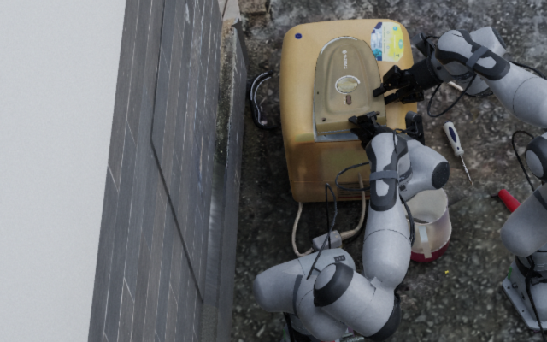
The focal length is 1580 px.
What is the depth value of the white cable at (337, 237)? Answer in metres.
4.26

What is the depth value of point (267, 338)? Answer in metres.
4.17

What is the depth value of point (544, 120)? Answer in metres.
3.59

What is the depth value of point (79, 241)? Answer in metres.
2.68

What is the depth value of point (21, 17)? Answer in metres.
2.34

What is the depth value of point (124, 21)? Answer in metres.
3.09

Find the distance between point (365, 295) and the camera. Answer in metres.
3.49

